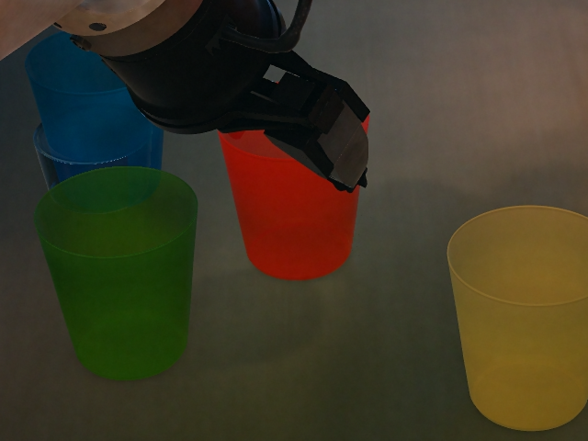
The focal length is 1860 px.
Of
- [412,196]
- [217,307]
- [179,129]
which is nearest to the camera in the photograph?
[179,129]

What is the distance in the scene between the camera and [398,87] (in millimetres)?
1127

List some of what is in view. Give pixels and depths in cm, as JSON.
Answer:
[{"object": "green plastic cup", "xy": [122, 233], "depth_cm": 92.5}]

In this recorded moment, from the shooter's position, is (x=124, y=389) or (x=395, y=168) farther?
(x=395, y=168)

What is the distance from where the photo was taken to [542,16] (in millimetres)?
1194

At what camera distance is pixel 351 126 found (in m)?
0.864

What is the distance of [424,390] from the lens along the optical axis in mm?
886

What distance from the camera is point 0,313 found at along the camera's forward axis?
0.952m

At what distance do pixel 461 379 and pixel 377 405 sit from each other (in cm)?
4.5

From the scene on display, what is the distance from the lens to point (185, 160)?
1.068 metres

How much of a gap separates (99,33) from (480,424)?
255 millimetres

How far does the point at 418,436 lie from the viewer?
85.9 cm

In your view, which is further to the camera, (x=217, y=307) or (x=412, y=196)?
(x=412, y=196)

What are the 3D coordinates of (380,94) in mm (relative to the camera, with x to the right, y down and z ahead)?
(52, -76, 1121)

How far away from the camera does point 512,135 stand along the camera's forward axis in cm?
107.5

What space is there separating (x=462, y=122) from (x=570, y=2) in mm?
167

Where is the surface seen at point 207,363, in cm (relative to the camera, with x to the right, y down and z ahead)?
(-4.3, 7.0, 91.1)

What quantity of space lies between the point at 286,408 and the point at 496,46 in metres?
0.370
